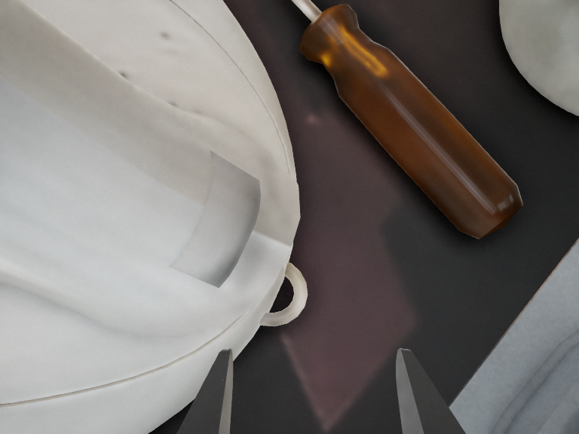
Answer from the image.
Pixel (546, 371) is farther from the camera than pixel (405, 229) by 0.45 metres.
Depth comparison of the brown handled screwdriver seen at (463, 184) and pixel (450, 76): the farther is pixel (450, 76).
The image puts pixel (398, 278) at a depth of 0.21 metres.
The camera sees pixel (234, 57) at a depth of 0.20 metres.
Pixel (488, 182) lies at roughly 0.20 metres from the camera.
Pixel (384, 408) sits 0.20 metres from the camera.
